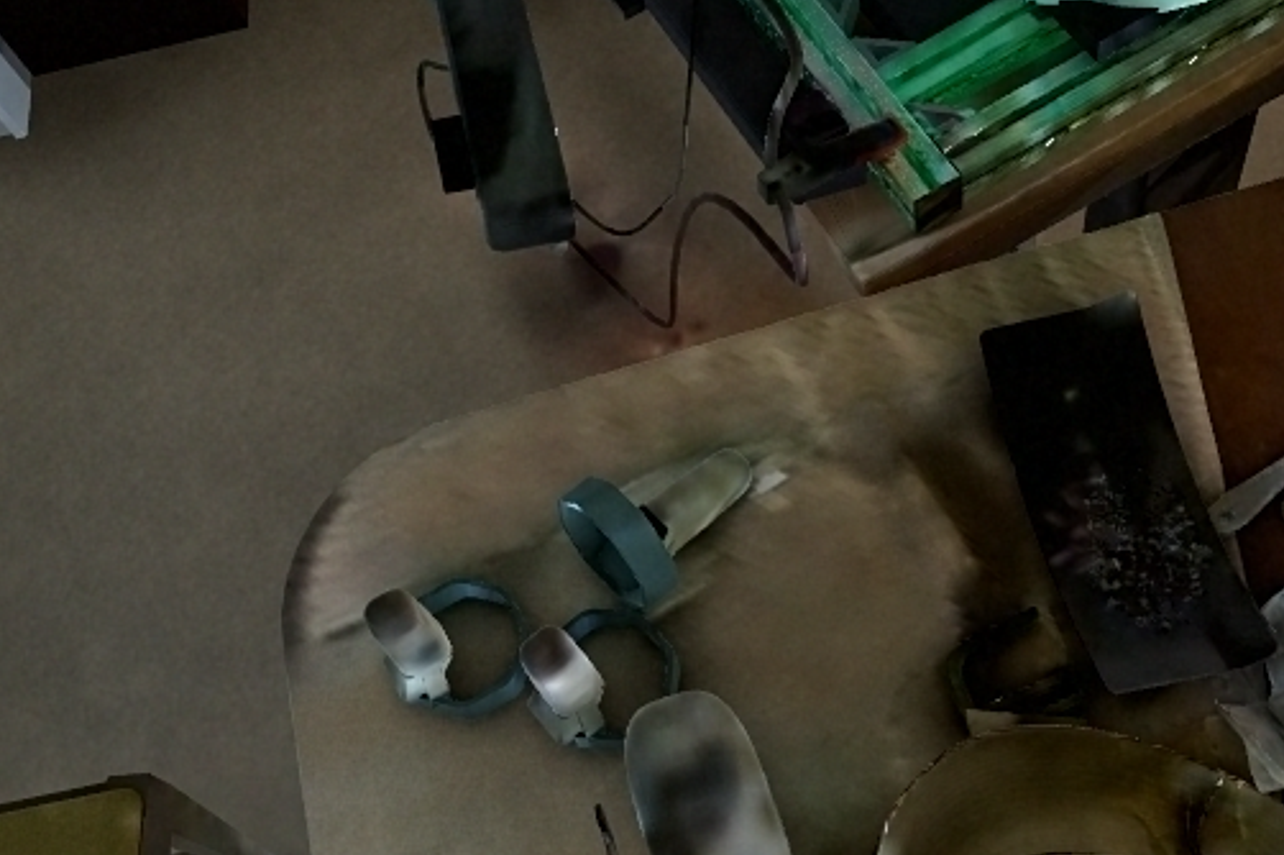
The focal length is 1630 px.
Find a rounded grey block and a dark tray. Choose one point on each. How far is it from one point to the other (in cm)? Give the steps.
Rounded grey block: at (714, 830), depth ≈ 94.4 cm
Dark tray: at (1103, 556), depth ≈ 102.7 cm
Offset in the image plane ≈ 30.0 cm
Depth offset = 102.7 - 94.4 = 8.3 cm
Straight-line distance = √(offset in the image plane² + depth offset²) = √(30.0² + 8.3²) = 31.1 cm
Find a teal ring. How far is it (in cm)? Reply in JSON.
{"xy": [625, 533], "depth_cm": 102.5}
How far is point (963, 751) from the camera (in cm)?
96.2
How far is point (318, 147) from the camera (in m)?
2.34
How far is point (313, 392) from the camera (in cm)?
217.1
